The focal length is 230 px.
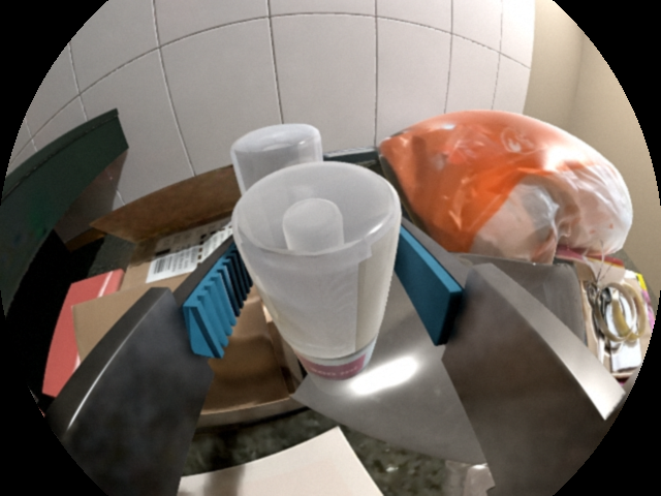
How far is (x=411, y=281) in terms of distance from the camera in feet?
0.202

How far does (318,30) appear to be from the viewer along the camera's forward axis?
0.916 feet

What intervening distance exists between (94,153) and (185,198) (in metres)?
0.252

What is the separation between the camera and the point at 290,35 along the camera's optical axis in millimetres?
275

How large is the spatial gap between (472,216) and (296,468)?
311 millimetres

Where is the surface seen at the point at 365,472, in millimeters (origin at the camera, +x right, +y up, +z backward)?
(26, -167, -111)

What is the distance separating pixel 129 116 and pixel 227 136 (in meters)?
0.217

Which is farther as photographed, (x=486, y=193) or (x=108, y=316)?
(x=486, y=193)

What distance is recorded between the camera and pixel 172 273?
0.187 meters

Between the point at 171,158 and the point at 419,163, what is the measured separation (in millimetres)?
458

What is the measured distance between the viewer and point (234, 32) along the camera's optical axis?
0.793ft

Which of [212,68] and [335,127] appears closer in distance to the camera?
[212,68]

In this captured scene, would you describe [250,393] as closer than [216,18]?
Yes

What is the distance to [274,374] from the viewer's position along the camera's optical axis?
111 millimetres

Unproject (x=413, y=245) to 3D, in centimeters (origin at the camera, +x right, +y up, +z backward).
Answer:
(2.3, 0.1, -6.1)

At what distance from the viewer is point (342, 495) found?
3.83 inches

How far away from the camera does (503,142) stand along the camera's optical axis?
0.231 m
